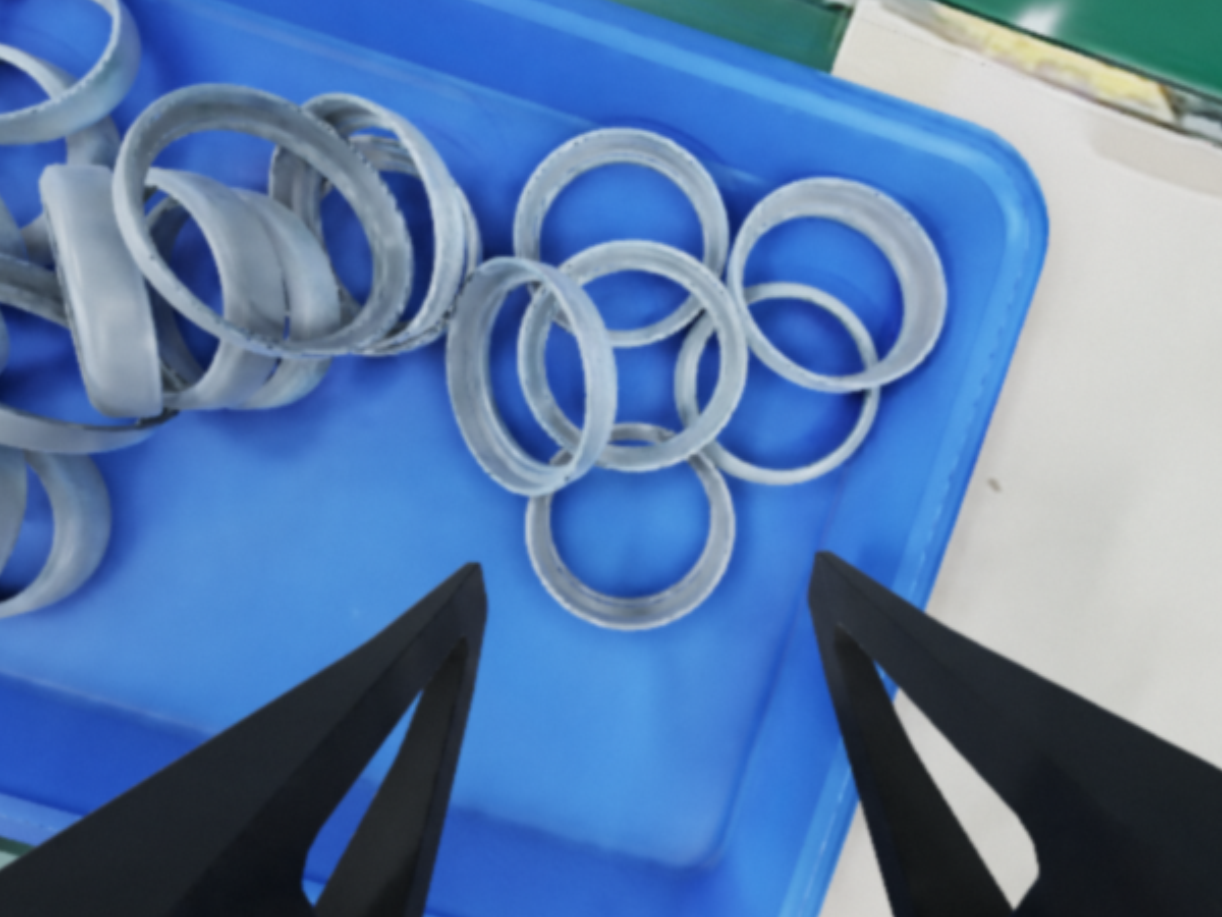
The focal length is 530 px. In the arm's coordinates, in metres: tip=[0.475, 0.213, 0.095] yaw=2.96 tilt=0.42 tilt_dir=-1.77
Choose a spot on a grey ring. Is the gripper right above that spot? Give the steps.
Grey ring: at (664, 602)
Going straight down, the gripper lands at: (640, 523)
Gap right in the image ≈ 0.007 m
Gap up in the image ≈ -0.023 m
Image right, in the arm's axes = (cos(yaw), sin(yaw)) = (cos(2.96), sin(2.96)) = (-0.984, 0.181)
Image up, in the arm's axes = (-sin(yaw), cos(yaw)) = (-0.181, -0.984)
Move = gap right * image right + gap up * image up = 0.007 * (-0.984, 0.181) + (-0.023) * (-0.181, -0.984) = (-0.003, 0.024) m
Target = tip + move = (0.475, 0.213) + (-0.003, 0.024) = (0.472, 0.237) m
Length of the move = sqrt((-0.003)^2 + 0.024^2) = 0.024 m
Lined up (within 0.02 m)? 0.024 >= 0.02, so no
